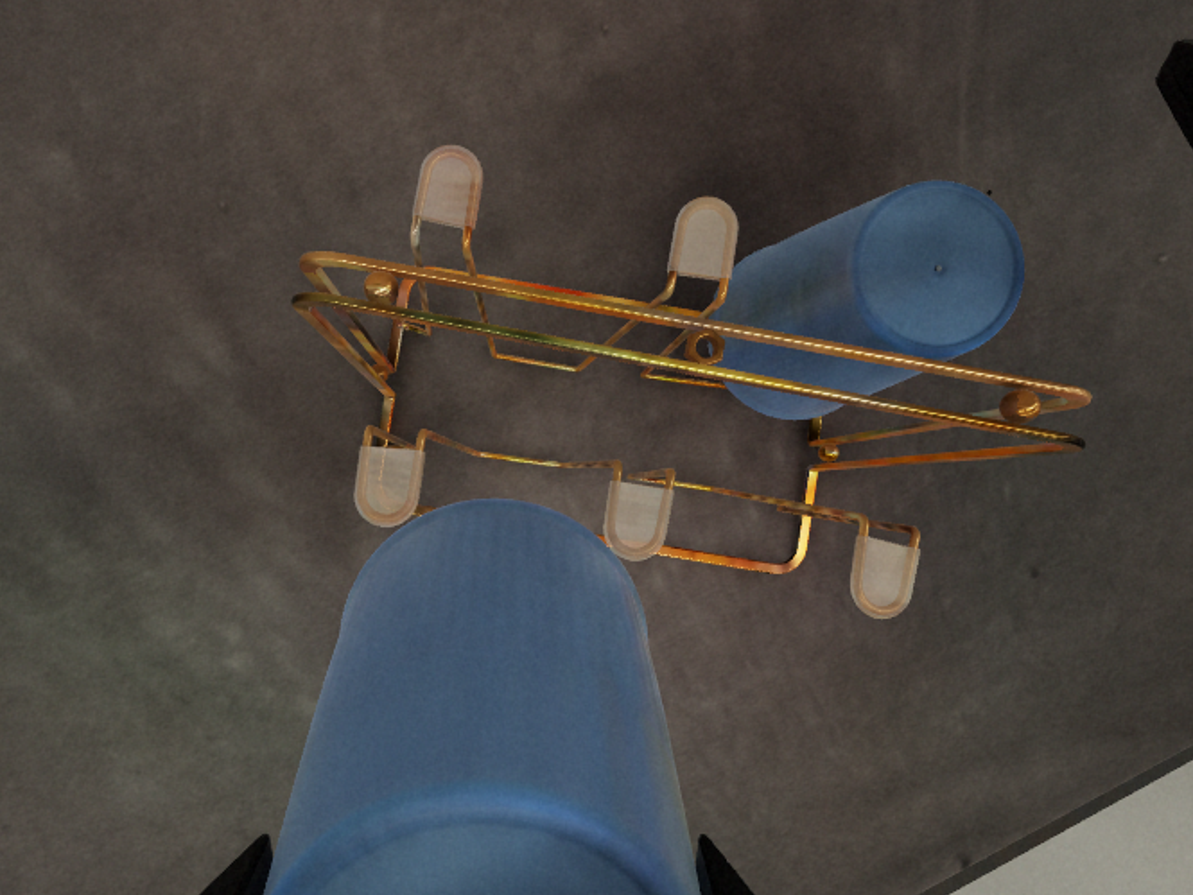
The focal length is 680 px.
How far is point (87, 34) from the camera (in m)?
0.355
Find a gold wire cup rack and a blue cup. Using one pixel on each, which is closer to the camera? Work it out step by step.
Gold wire cup rack: at (388, 492), depth ≈ 21.2 cm
Blue cup: at (533, 861), depth ≈ 7.7 cm
Depths: 7.7 < 21.2
Closer: blue cup
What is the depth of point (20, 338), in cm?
35.0
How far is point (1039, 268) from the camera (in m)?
0.367
